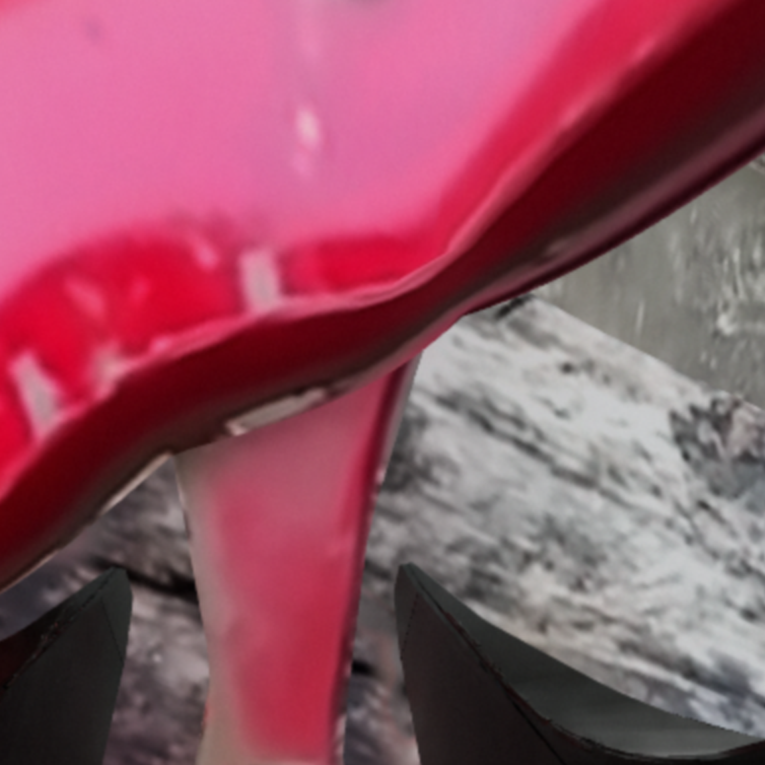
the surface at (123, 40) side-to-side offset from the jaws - Left: 1.5 cm
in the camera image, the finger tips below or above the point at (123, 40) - Below
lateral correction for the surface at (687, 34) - Right
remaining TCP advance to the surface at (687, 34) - 1.7 cm
